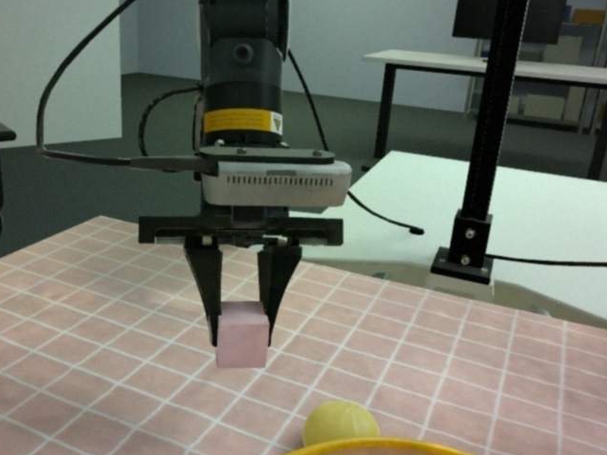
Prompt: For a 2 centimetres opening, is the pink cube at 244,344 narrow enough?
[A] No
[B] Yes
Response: [A]

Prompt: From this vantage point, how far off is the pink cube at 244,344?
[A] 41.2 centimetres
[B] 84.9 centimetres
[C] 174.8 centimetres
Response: [A]

